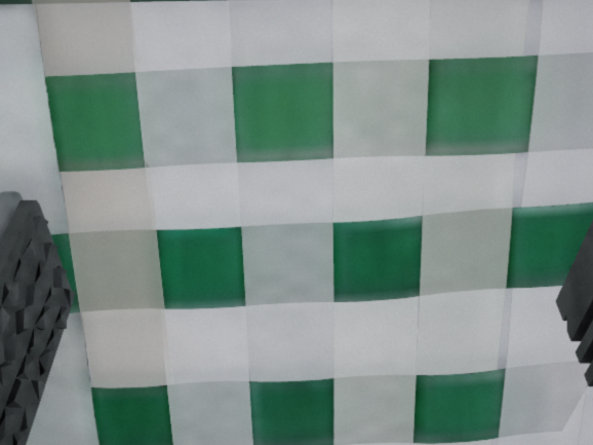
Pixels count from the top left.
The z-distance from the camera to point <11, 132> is 114 mm.
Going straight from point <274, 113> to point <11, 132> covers 49 mm.
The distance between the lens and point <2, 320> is 75 mm.
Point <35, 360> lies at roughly 87 mm from the camera.
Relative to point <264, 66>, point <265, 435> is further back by 24 mm.
